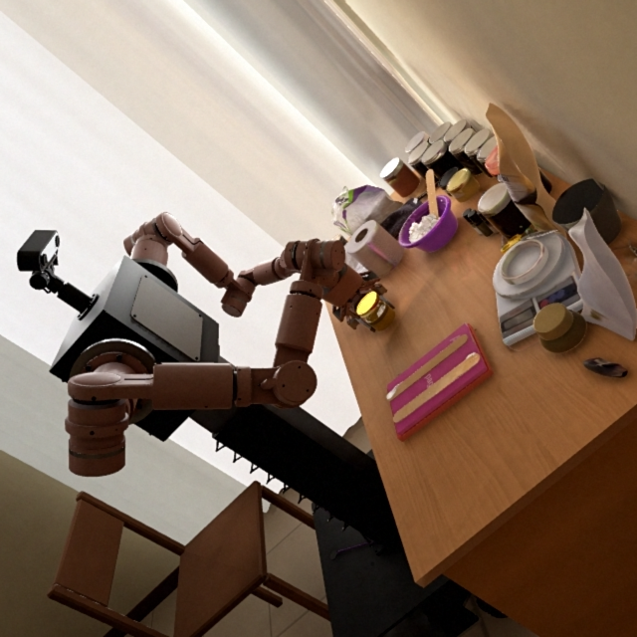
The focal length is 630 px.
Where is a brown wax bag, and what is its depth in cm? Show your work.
Pixel: (520, 172)
Edges: (503, 182), (538, 166)
Size in the image = √((538 - 503)² + (182 - 166)²) = 38 px
Actual size ≈ 6.8 cm
Distance from the camera = focal length · actual size / size in the image = 630 · 6.8 / 38 = 112.7 cm
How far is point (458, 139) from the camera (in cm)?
157.1
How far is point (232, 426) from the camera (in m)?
1.443
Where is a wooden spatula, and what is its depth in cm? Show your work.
Pixel: (442, 383)
Edges: (394, 421), (478, 354)
Size in the image = √((478 - 394)² + (421 - 354)²) = 107 px
Actual size ≈ 20.3 cm
Distance from the camera = focal length · actual size / size in the image = 630 · 20.3 / 107 = 119.5 cm
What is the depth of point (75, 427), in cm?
93.8
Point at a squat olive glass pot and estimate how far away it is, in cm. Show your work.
Pixel: (578, 324)
Edges: (546, 350), (584, 318)
Size in the image = √((584 - 546)² + (350 - 318)²) = 50 px
Actual size ≈ 7.5 cm
Distance from the camera = focal length · actual size / size in the image = 630 · 7.5 / 50 = 94.5 cm
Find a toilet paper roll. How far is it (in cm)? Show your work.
Pixel: (381, 248)
Edges: (361, 264), (389, 233)
Size in the image = √((389 - 361)² + (264 - 233)²) = 42 px
Actual size ≈ 10.4 cm
Distance from the camera = focal length · actual size / size in the image = 630 · 10.4 / 42 = 156.0 cm
